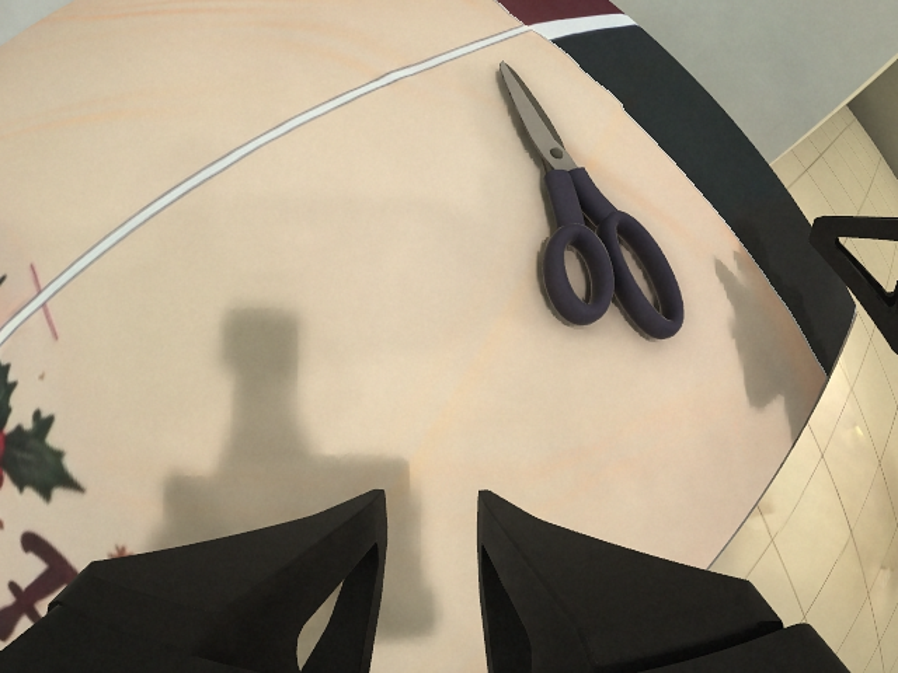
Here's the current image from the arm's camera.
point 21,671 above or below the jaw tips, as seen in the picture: Below
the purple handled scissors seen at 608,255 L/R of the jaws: Right
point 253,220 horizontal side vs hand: Left
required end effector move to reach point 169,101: 17 cm to the left / 16 cm up / 13 cm forward
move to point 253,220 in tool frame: 9 cm to the left / 8 cm up / 11 cm forward
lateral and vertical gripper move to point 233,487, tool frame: 8 cm to the left / 3 cm down
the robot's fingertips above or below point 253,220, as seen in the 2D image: Below
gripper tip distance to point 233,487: 10 cm
